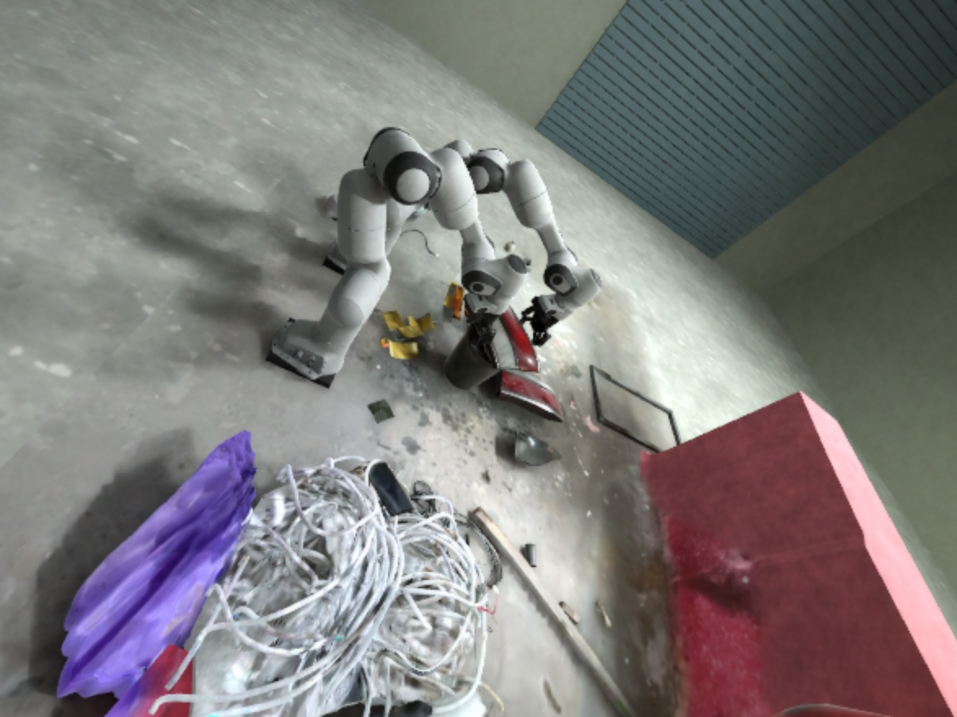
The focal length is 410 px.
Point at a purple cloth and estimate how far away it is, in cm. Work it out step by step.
Pixel: (114, 608)
Endpoints: (127, 537), (200, 610)
Apparent span = √((200 − 127)² + (610 − 537)²) = 103 px
True span ≈ 18.9 cm
Depth = focal length × true span / apparent span = 410 × 18.9 / 103 = 75.2 cm
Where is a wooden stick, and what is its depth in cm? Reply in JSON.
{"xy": [577, 642], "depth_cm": 116.9}
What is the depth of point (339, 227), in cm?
92.1
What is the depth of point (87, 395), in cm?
94.4
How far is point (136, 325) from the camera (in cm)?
108.9
